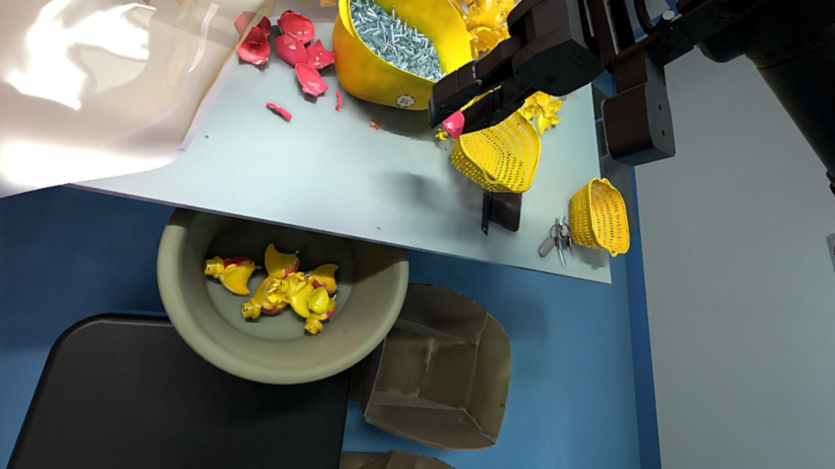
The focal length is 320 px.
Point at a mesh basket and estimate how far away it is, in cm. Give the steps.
Position in the image: (582, 219)
Opposite edges: (595, 177), (601, 249)
Size in pixels = √((601 - 595)² + (249 - 177)²) = 72 px
Physical size ≈ 16.9 cm
Depth = focal length · physical size / size in pixels = 320 · 16.9 / 72 = 75.1 cm
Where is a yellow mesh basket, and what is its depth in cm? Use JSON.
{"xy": [480, 175], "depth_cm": 54.5}
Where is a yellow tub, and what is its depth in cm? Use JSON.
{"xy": [384, 85], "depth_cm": 44.4}
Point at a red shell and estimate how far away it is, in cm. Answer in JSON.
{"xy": [314, 82], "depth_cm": 45.2}
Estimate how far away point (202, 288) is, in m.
0.48
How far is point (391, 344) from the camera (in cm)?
125.6
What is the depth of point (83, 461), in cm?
55.0
